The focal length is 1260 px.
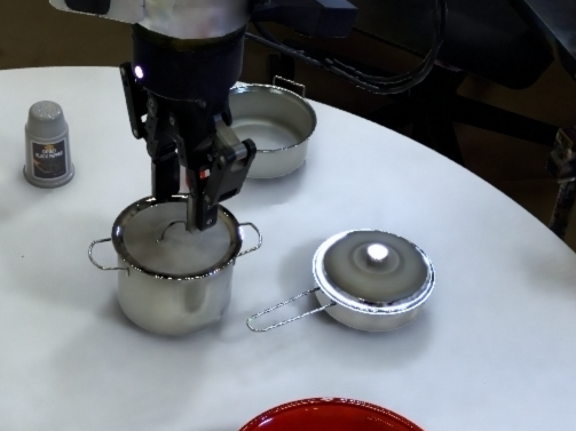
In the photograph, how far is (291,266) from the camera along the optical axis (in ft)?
3.400

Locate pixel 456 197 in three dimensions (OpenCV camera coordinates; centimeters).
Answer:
(15.0, -1.6, 112.3)

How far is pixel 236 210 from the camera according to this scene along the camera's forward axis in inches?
42.67

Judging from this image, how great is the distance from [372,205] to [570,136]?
0.178 meters

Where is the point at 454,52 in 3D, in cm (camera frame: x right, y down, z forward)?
(23.4, -23.0, 177.9)

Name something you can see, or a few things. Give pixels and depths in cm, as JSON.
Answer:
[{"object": "silver small pan", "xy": [376, 319], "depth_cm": 97.3}, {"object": "grey shaker", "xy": [45, 159], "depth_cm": 106.6}]

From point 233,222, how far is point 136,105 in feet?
0.403

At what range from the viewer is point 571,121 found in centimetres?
249.0

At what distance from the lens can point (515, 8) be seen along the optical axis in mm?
1189

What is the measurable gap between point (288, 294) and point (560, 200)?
27.8 centimetres

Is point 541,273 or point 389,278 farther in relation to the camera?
point 541,273

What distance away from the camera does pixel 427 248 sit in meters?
1.068

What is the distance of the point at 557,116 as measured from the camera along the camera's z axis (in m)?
2.501

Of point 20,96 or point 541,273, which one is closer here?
point 541,273

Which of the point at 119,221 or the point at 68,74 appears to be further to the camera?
the point at 68,74

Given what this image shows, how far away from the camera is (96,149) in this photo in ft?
3.713

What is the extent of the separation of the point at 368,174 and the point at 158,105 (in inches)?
12.51

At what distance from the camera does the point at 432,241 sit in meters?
1.075
